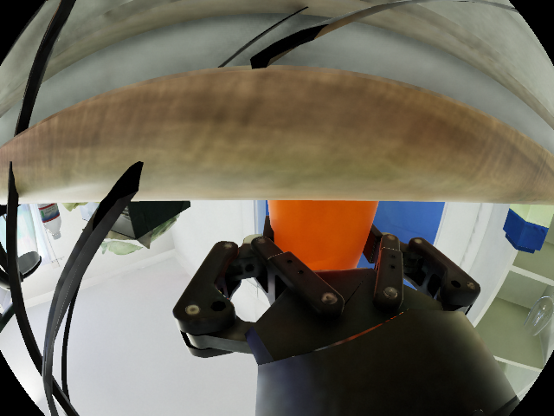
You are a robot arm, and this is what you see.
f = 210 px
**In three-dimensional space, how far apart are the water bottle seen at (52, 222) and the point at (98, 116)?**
Roughly 25.3 inches

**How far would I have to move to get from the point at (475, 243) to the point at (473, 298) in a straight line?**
Roughly 28.7 inches

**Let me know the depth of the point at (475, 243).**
Roughly 19.6 inches

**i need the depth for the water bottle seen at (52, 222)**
Roughly 13.3 inches

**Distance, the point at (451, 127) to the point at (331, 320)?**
Roughly 2.6 inches

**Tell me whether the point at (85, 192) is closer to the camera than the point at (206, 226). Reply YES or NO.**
YES

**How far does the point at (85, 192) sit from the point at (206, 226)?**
Roughly 75.6 inches

